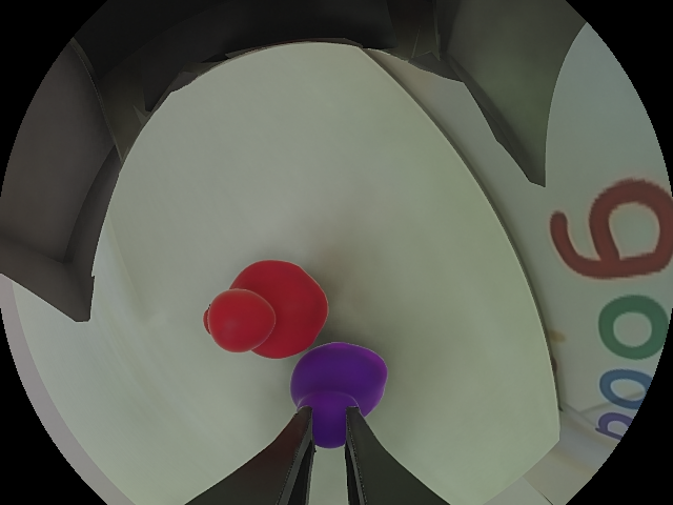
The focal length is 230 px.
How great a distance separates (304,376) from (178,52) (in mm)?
116

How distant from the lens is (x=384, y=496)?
0.028 m

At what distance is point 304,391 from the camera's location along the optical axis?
97 mm

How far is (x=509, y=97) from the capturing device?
0.037 feet

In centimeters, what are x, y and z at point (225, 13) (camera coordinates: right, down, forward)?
(-0.8, -1.7, 0.9)

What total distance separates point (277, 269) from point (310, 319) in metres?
0.027

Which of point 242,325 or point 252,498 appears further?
point 242,325

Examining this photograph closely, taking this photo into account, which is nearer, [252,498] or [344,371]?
[252,498]

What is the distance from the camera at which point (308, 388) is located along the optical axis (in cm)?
9.7

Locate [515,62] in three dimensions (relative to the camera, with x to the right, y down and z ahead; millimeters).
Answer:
(13, -13, 9)

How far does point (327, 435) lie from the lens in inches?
2.77

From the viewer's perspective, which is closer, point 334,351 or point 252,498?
point 252,498

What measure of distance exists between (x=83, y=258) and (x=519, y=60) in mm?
33

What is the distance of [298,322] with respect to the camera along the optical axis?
97 mm

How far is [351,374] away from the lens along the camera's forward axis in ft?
0.323

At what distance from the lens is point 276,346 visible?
0.099 m
